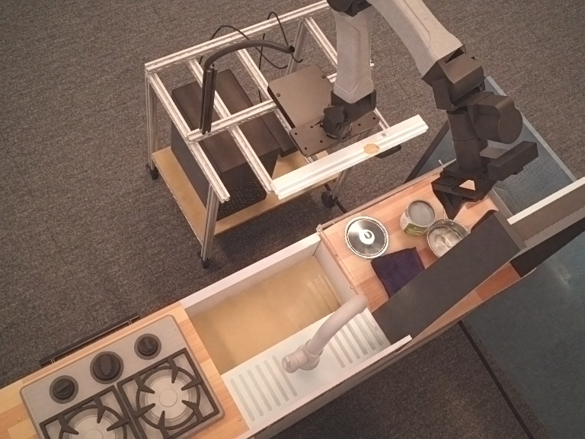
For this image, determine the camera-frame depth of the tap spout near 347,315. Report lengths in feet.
3.6

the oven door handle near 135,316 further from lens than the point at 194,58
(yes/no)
no

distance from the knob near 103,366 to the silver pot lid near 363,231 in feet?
1.9

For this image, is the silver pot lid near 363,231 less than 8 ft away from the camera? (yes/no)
yes

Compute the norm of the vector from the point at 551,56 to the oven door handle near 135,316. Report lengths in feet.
6.0

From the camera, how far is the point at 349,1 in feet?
3.7

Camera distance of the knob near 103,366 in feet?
3.9

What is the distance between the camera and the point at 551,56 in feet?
8.0

